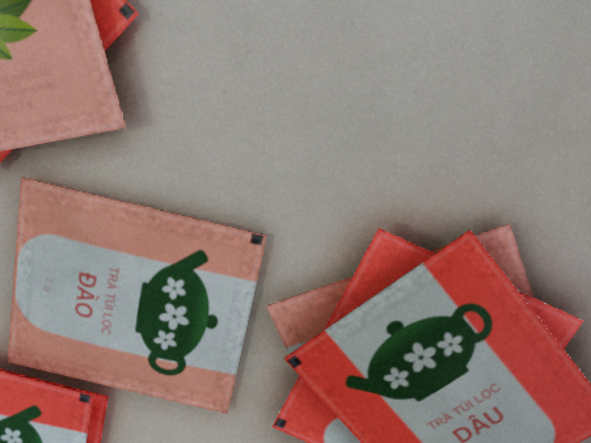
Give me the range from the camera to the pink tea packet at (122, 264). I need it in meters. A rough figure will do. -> About 0.18m
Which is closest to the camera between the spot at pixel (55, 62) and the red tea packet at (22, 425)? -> The spot at pixel (55, 62)
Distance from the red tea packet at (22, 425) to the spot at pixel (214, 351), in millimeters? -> About 70mm
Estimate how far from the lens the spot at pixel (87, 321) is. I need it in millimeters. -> About 186mm
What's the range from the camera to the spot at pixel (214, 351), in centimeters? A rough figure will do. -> About 19cm
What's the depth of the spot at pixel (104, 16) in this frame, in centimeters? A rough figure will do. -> About 16cm
